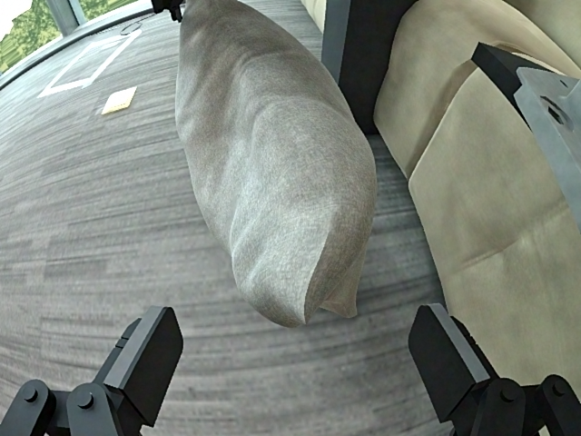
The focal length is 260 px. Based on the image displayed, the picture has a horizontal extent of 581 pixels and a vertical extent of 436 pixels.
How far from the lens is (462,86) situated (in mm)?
263

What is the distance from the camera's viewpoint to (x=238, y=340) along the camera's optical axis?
1.354ft

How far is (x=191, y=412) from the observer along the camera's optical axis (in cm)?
34.7

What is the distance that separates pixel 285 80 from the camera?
6.54 inches

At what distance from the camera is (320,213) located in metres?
0.10

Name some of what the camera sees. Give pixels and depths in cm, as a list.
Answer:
- light grey cushion (274, 191): 12.2 cm

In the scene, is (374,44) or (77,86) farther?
(77,86)

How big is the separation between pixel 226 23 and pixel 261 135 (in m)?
0.18

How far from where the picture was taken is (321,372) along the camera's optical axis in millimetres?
388

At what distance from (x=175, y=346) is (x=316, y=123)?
119 millimetres

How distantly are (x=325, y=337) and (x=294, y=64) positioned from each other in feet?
1.33

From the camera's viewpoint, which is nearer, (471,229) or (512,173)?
(512,173)

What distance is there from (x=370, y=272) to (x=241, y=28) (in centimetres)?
43.7

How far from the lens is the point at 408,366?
38.6 cm

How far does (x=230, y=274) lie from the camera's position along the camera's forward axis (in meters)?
0.47

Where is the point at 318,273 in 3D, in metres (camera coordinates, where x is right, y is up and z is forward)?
(0.009, -0.017, 0.079)

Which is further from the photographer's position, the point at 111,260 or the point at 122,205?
the point at 122,205

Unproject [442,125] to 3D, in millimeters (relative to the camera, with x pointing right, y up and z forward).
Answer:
(223, 135, 324)
